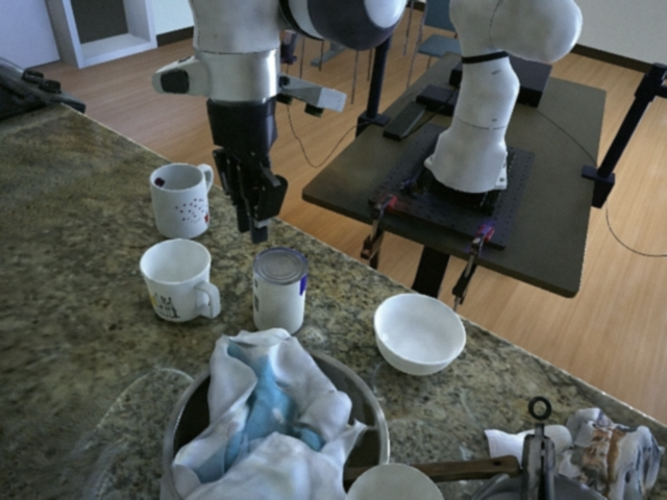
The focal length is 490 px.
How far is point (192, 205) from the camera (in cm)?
81.1
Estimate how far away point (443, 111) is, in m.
1.459
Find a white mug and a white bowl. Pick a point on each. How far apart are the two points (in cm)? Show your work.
White mug: pixel (171, 272), depth ≈ 74.3 cm
White bowl: pixel (424, 334), depth ≈ 72.2 cm
Offset in the image plane ≈ 39.0 cm
Depth offset = 74.3 - 72.2 = 2.1 cm
Straight-line distance = √(offset in the image plane² + depth offset²) = √(39.0² + 2.1²) = 39.1 cm
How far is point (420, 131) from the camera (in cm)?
134.4
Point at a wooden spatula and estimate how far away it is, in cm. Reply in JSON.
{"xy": [512, 463], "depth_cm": 45.7}
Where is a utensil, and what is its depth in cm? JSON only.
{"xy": [538, 445], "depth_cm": 44.6}
